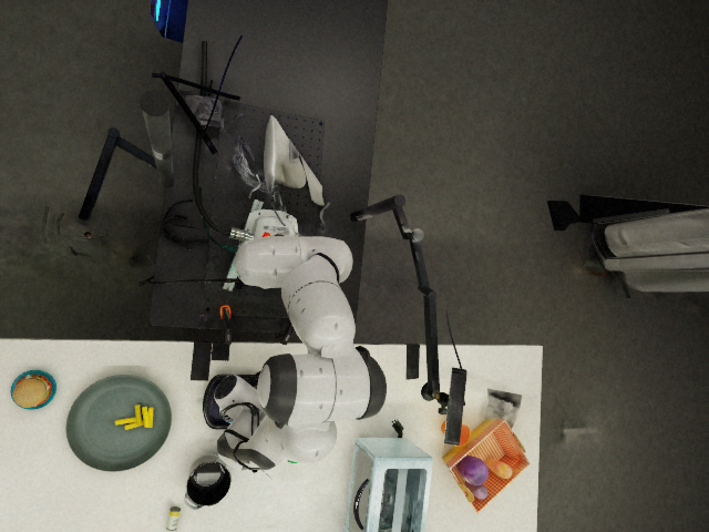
Question: 0.24 metres wide hole, the black pot seen at <208, 486> pass or not
Yes or no?
Answer: Yes.

Question: Tell me how far into the scene the grey plate seen at <106, 394> sits, measured from the camera. (Unit: metres)
Answer: 1.26

Question: Out of the small teal plate seen at <52, 395> and the purple toy fruit seen at <469, 472>, which is closer in?
Answer: small teal plate

Question: How far apart, point to point, are the white pointed shell seen at <277, 160> and the grey plate seen at <106, 394>, in metres?
Answer: 0.79

